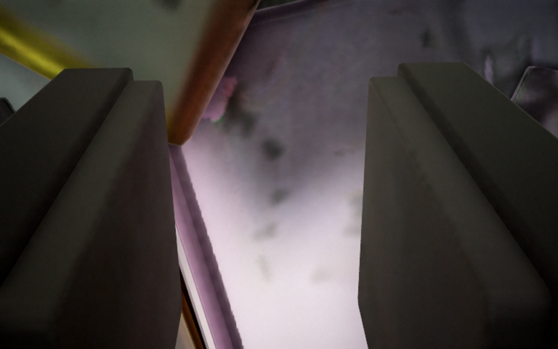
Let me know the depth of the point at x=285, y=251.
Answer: Around 5.3 inches.
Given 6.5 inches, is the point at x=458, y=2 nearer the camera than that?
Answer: Yes.
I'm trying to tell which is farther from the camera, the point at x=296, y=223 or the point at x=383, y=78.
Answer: The point at x=296, y=223 is the farther one.
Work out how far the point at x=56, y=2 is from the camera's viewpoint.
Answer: The depth is 4.5 inches.
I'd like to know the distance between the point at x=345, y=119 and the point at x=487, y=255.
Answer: Best guess: 3.8 inches.
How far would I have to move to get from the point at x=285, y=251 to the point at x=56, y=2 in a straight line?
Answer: Around 2.6 inches, point to point.
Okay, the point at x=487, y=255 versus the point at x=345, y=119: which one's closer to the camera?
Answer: The point at x=487, y=255, I think.
